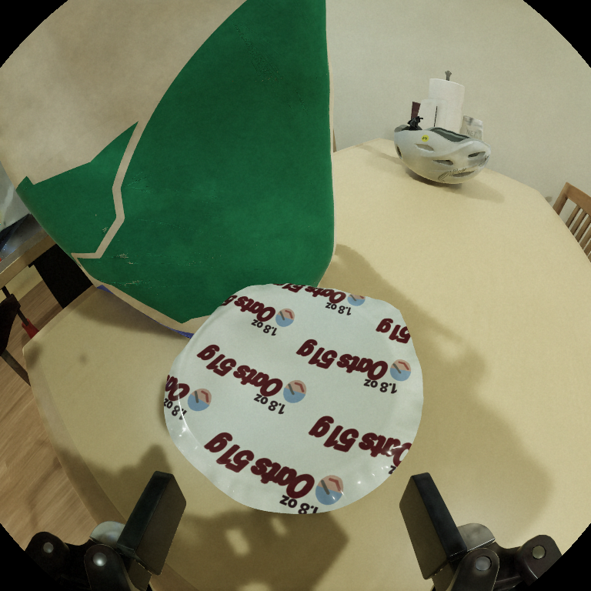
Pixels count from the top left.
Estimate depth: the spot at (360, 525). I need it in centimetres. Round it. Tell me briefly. Close to 10 centimetres.
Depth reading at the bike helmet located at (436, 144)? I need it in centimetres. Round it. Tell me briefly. About 40 centimetres.
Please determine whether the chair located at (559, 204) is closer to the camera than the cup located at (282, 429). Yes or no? no
